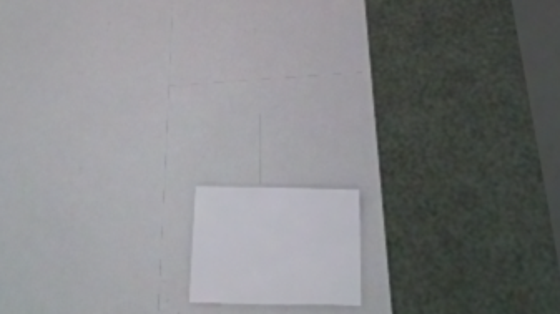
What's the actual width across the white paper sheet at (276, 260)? My estimate is 10.0 cm.
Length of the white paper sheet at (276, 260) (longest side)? That's around 14.5 cm.
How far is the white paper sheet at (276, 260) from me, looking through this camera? That's 50.6 cm.
